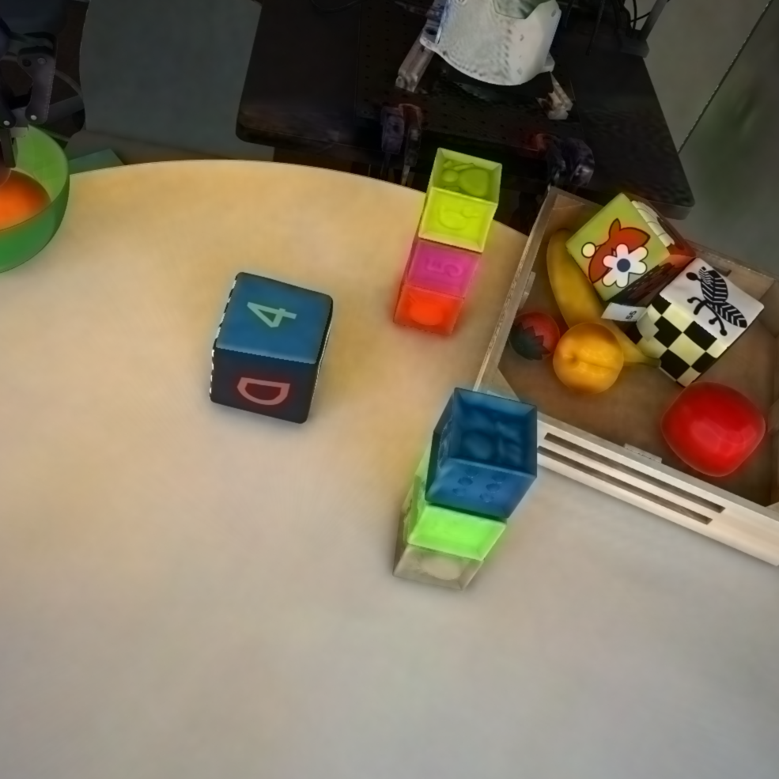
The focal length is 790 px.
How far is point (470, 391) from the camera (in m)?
0.49
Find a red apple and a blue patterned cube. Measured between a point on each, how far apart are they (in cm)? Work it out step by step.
Red apple: at (732, 429), depth ~ 63.5 cm
Blue patterned cube: at (266, 334), depth ~ 59.1 cm
Difference in the image plane ~ 37.4 cm
Depth difference = 63.5 - 59.1 = 4.4 cm
Straight-line distance = sqrt(difference in the image plane**2 + depth difference**2) = sqrt(37.4**2 + 4.4**2) = 37.7 cm
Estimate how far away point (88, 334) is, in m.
0.66
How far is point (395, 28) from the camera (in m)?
1.12
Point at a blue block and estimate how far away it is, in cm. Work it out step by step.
Location: (487, 435)
Opposite edges: (472, 510), (497, 397)
Apparent size = sqrt((497 - 472)**2 + (510 - 397)**2) = 116 px
Physical size ~ 7.4 cm
Depth = focal length * physical size / apparent size = 790 * 7.4 / 116 = 50.4 cm
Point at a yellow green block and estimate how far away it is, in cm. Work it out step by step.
Location: (448, 206)
Opposite edges: (450, 245), (472, 155)
Apparent size = sqrt((472 - 450)**2 + (245 - 155)**2) = 93 px
Physical size ~ 7.5 cm
Depth = focal length * physical size / apparent size = 790 * 7.5 / 93 = 63.7 cm
